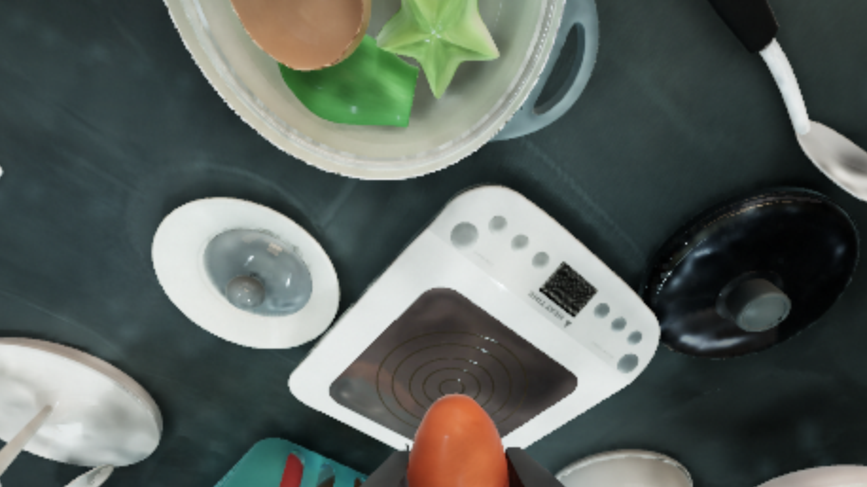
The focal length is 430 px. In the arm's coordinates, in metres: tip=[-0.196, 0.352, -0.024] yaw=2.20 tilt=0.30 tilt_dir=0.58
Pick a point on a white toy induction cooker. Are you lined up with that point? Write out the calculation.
White toy induction cooker: at (536, 323)
Spot straight below the gripper: (458, 448)
Offset right in the image: about 0.040 m
Offset up in the image: about -0.008 m, ignoring height (the point only appears above the landing spot because of the viewpoint)
Image right, in the arm's axes = (cos(yaw), sin(yaw)) = (cos(2.20), sin(2.20)) = (-0.589, 0.808)
Image up, in the arm's axes = (-sin(yaw), cos(yaw)) = (-0.808, -0.589)
Move = offset right * image right + offset up * image up = 0.040 * (-0.589, 0.808) + (-0.008) * (-0.808, -0.589) = (-0.017, 0.037) m
Target = tip + move = (-0.196, 0.352) + (-0.017, 0.037) = (-0.213, 0.389) m
Length of the move = sqrt((-0.017)^2 + 0.037^2) = 0.041 m
Lined up (within 0.02 m)? 0.041 >= 0.02, so no
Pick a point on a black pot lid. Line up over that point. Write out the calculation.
Black pot lid: at (714, 264)
Spot straight below the gripper: (458, 448)
Offset right in the image: about 0.133 m
Offset up in the image: about 0.016 m
Image right, in the arm's axes = (cos(yaw), sin(yaw)) = (cos(2.20), sin(2.20)) = (-0.589, 0.808)
Image up, in the arm's axes = (-sin(yaw), cos(yaw)) = (-0.808, -0.589)
Move = offset right * image right + offset up * image up = 0.133 * (-0.589, 0.808) + 0.016 * (-0.808, -0.589) = (-0.091, 0.098) m
Target = tip + move = (-0.196, 0.352) + (-0.091, 0.098) = (-0.287, 0.450) m
Length of the move = sqrt((-0.091)^2 + 0.098^2) = 0.134 m
Lined up before the move (within 0.02 m)? 0.134 >= 0.02, so no
